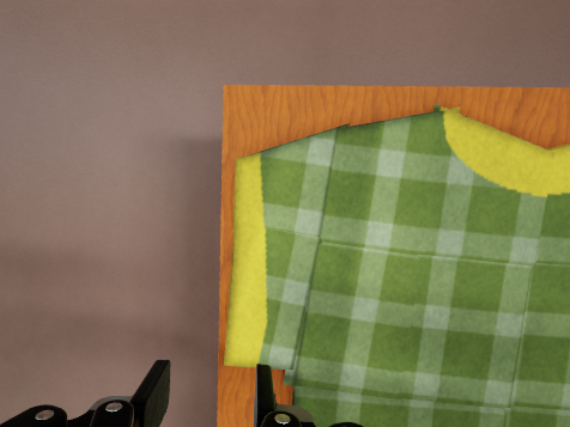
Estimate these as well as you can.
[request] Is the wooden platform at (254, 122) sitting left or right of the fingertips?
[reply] right
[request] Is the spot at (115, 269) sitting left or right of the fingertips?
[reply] left
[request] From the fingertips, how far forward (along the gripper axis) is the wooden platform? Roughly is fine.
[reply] 6 cm
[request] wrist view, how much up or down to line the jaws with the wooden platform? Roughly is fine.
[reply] 13 cm up
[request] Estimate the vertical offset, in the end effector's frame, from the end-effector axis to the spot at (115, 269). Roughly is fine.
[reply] 2 cm up
